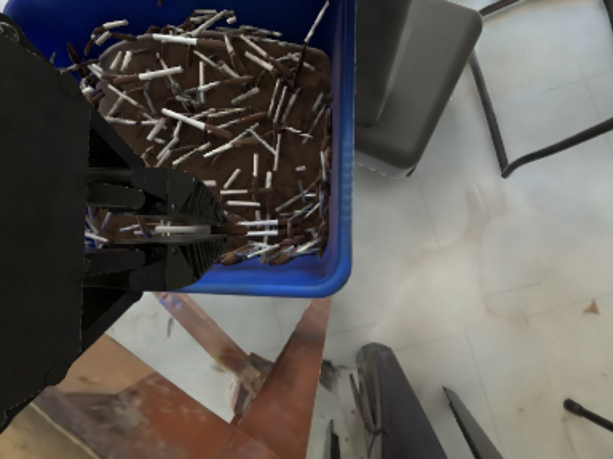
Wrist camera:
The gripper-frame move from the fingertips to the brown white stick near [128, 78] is 108 mm to the left, 140 mm up and 48 mm forward.
